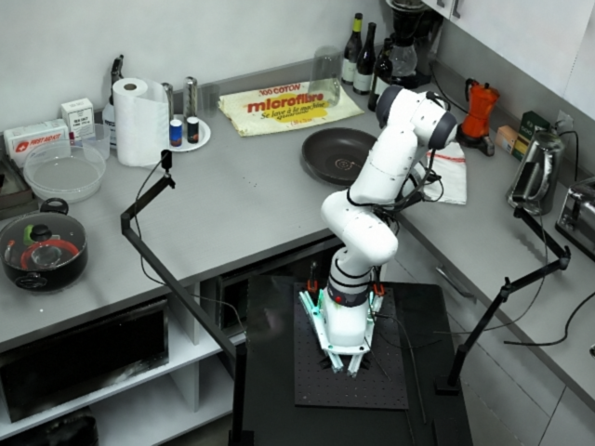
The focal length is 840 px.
How far back from the lens is the point at (x=315, y=136)? A rough figure will do.
About 10 ft.

Say whether the drawer near (x=482, y=381) sits closer to the lens than the point at (x=358, y=444) does.
No.

Estimate how far the paper towel roll near (x=132, y=131) lies from the drawer near (x=482, y=381) in the physical scene. A rough figure will do.
About 5 ft.

